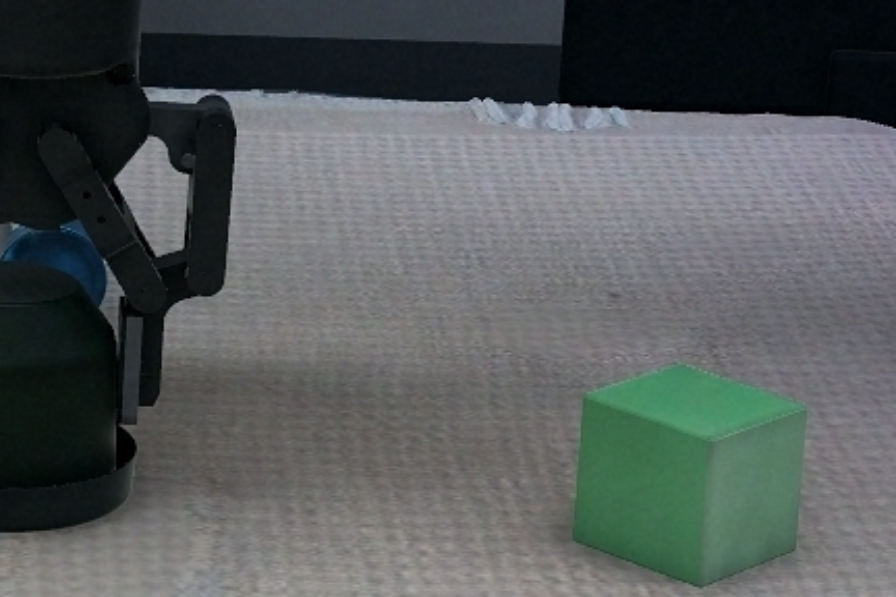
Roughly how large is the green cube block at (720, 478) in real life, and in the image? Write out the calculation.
Actual span: about 7.0 cm
Edges: (578, 467), (800, 485)
Apparent span = sqrt((800 - 578)^2 + (485 - 467)^2) = 223 px
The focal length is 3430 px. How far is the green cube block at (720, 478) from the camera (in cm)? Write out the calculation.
Distance = focal length * actual span / apparent span = 3430 * 7.0 / 223 = 107.7 cm
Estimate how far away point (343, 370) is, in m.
1.240
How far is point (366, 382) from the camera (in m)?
1.228
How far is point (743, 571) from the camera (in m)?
1.075
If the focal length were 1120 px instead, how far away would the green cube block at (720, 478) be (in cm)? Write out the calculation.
Distance = focal length * actual span / apparent span = 1120 * 7.0 / 223 = 35.2 cm
